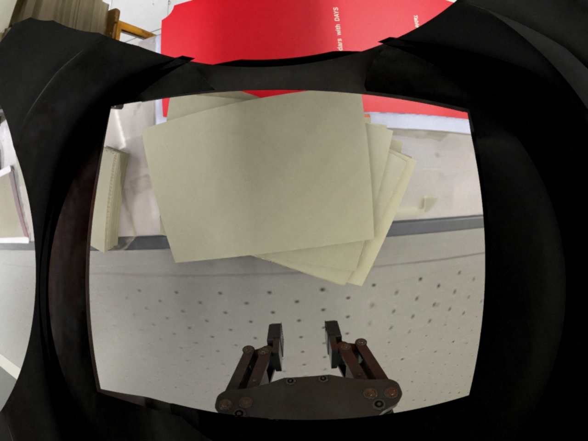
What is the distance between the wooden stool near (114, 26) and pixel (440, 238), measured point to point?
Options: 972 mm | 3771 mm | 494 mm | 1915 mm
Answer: 972 mm
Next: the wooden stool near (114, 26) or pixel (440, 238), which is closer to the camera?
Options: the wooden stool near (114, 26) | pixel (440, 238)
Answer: pixel (440, 238)
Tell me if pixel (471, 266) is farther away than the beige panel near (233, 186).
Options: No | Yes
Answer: Yes
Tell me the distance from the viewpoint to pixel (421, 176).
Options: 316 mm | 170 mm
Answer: 316 mm
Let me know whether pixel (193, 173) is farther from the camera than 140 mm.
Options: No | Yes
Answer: Yes
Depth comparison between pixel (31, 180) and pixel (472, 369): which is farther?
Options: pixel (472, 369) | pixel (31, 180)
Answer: pixel (472, 369)
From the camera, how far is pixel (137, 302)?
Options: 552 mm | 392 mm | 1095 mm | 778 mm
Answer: 392 mm
